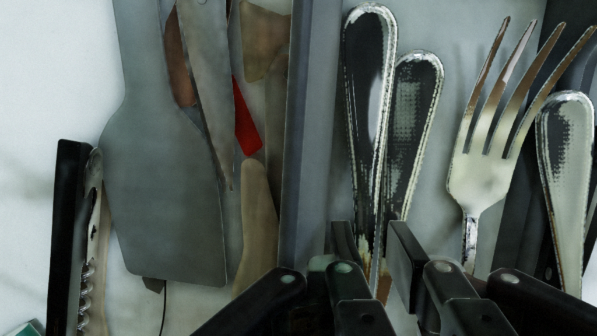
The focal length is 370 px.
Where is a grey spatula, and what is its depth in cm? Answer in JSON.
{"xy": [155, 244], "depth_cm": 18.3}
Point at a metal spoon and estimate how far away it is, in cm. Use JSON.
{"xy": [360, 35], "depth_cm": 15.2}
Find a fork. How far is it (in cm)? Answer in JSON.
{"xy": [477, 181], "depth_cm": 16.9}
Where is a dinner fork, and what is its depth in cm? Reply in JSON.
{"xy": [575, 123], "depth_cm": 15.3}
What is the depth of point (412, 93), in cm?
15.9
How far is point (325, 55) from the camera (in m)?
0.14
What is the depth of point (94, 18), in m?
0.16
